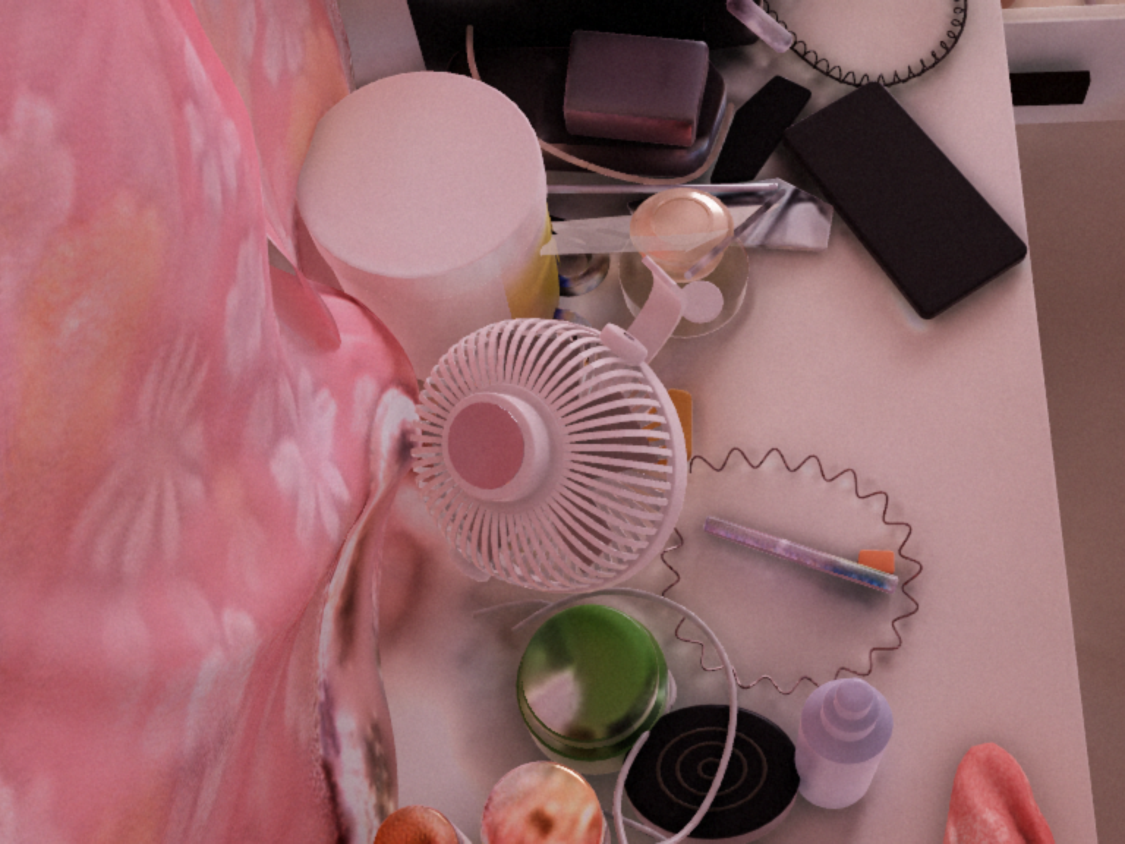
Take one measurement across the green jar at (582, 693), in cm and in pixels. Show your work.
Physical size ≈ 7.6 cm
Endpoints: (540, 748), (639, 621)
Apparent size = √((639 − 540)² + (748 − 621)²) = 161 px
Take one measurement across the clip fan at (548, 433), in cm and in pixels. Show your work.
Physical size ≈ 12.6 cm
Endpoints: (548, 319), (548, 591)
Apparent size = 591 − 319 = 272 px
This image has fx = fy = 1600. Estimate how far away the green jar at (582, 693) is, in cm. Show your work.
Depth = focal length × physical size ÷ apparent size = 1600 × 7.6 ÷ 161 = 75.5 cm
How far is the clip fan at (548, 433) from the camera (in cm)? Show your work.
Depth = focal length × physical size ÷ apparent size = 1600 × 12.6 ÷ 272 = 74.1 cm
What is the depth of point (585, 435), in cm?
67.9
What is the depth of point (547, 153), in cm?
89.8
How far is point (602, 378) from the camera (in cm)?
68.6
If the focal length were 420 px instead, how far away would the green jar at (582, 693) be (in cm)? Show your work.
Depth = focal length × physical size ÷ apparent size = 420 × 7.6 ÷ 161 = 19.8 cm
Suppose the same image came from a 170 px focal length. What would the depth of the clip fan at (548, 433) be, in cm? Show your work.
Depth = focal length × physical size ÷ apparent size = 170 × 12.6 ÷ 272 = 7.9 cm
